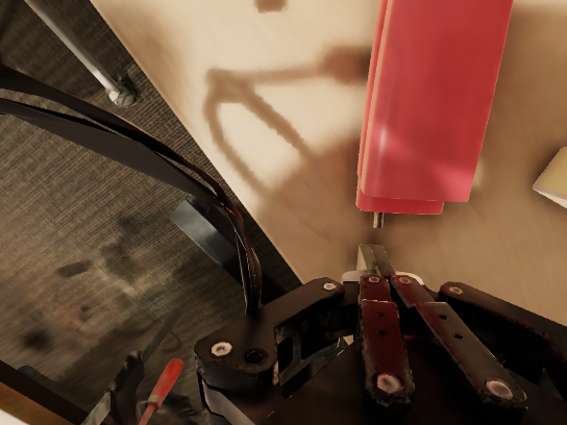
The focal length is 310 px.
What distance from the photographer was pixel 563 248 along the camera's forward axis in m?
0.15

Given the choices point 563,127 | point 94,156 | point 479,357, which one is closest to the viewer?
point 479,357

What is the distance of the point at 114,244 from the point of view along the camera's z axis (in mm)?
1065

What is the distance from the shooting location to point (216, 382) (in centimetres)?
7.9

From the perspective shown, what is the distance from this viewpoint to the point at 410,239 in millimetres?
163

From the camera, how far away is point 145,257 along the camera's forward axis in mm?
1066

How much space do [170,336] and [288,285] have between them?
49.0 cm

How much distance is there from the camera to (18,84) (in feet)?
0.26

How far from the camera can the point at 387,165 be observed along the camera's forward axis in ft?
0.38

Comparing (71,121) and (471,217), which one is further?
(471,217)

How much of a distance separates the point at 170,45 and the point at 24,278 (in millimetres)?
1306

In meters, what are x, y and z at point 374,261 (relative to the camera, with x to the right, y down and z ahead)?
(0.044, 0.025, 0.139)

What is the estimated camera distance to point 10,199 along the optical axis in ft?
3.48

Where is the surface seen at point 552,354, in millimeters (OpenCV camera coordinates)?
(80, 42, 77)

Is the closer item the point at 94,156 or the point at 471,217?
the point at 471,217

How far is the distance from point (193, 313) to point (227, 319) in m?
0.12

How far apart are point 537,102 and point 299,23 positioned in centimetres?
11.2

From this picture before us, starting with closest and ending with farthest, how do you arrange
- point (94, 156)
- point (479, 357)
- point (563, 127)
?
point (479, 357), point (563, 127), point (94, 156)

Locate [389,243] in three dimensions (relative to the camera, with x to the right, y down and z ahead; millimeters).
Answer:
(60, 20, 165)

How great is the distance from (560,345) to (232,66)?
0.16m

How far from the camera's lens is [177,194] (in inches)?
39.16

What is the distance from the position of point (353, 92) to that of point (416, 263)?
9.4 cm
